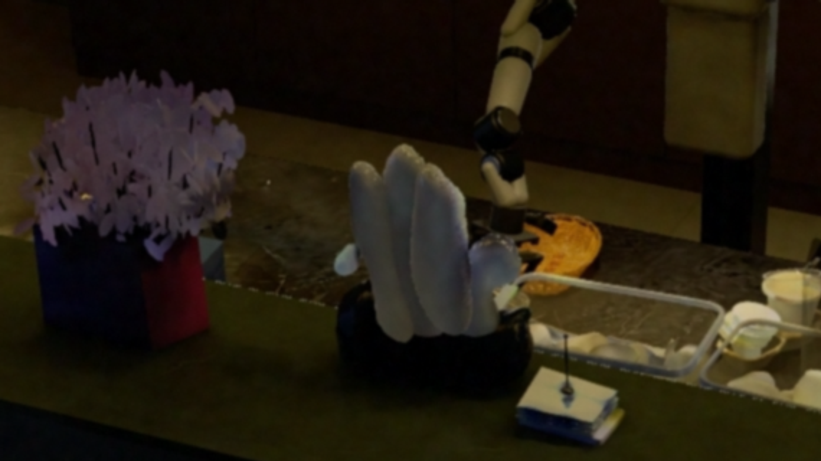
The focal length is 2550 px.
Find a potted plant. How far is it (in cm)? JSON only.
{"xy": [81, 244], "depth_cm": 373.2}
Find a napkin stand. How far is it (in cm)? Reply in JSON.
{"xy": [559, 395], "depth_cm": 359.1}
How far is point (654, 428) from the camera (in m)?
3.595
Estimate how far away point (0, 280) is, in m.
3.972
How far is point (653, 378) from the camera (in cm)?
371.8
